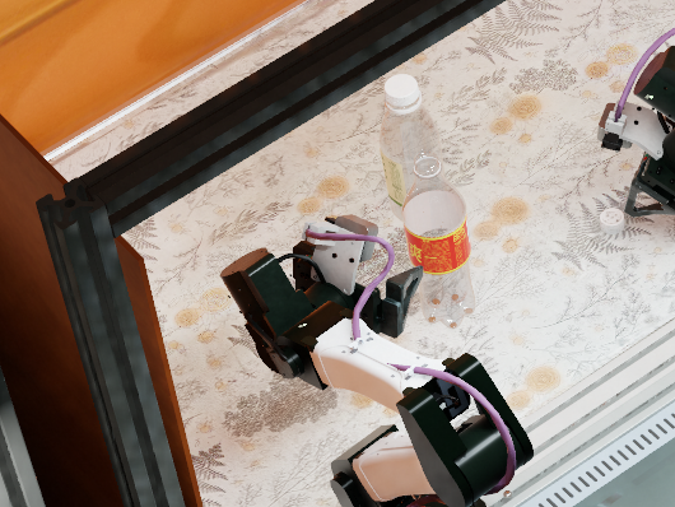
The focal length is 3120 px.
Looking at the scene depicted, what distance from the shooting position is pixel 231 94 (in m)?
2.430

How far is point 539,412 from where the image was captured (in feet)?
11.348

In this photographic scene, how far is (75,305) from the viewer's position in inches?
96.83

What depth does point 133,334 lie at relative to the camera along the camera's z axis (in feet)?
8.113

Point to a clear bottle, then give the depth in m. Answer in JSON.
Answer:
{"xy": [441, 227], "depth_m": 3.423}

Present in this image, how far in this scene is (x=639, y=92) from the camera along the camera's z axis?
342.0 centimetres

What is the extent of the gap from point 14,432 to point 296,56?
367 mm

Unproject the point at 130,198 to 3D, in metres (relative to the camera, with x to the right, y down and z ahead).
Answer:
(-0.158, -0.042, 2.380)

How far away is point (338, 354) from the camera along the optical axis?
3.127m

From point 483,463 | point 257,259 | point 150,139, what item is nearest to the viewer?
point 150,139

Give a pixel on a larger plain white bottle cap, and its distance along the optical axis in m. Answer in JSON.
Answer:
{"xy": [401, 88], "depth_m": 3.537}

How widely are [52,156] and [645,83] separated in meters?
0.820

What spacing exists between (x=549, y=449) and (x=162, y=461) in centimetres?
91.7

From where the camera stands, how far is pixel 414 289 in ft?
11.013

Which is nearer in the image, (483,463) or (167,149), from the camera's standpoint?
(167,149)

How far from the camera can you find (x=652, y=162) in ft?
11.446

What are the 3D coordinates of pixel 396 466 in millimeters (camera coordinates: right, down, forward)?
(60, 216, 3159)

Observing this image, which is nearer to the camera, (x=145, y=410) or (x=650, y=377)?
(x=145, y=410)

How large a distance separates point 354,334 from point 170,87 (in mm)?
871
